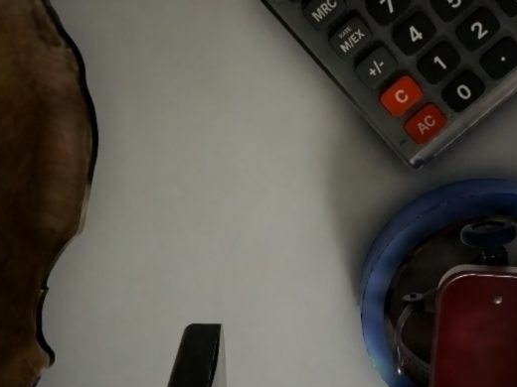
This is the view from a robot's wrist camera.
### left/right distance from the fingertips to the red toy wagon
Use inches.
2.1 inches right

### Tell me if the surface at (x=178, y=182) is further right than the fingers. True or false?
false

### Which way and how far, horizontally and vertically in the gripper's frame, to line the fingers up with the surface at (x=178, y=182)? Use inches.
3.0 inches left; 0.6 inches down

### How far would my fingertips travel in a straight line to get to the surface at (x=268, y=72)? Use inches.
7.0 inches

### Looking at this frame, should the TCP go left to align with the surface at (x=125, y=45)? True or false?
true

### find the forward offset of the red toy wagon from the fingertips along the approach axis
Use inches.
5.4 inches

